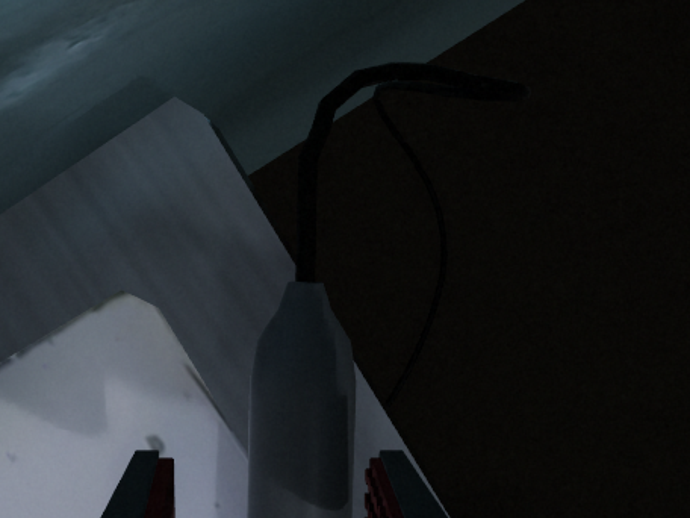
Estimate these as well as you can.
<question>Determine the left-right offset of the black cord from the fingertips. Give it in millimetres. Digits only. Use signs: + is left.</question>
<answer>-43</answer>
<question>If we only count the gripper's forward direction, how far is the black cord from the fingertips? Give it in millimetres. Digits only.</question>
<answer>70</answer>
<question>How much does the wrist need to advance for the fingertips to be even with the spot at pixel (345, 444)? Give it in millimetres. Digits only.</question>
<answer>20</answer>
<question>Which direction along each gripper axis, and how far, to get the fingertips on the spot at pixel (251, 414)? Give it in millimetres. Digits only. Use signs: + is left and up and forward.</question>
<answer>[3, 10, 25]</answer>
